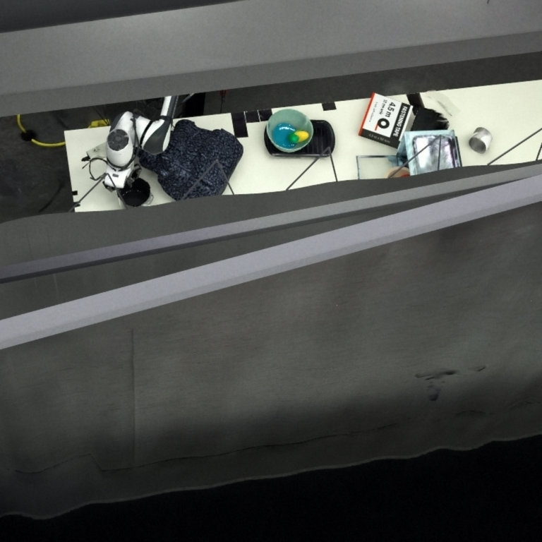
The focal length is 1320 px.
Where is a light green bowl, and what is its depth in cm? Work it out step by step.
Pixel: (283, 116)
Edges: (273, 113), (305, 146)
Size in the image = sqrt((305 - 273)^2 + (146 - 113)^2) = 46 px
Actual size ≈ 16.4 cm
Depth = focal length * actual size / size in the image = 1320 * 16.4 / 46 = 470.6 cm
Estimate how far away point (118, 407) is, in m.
3.932
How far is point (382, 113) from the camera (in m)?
4.785
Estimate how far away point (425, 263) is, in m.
3.332
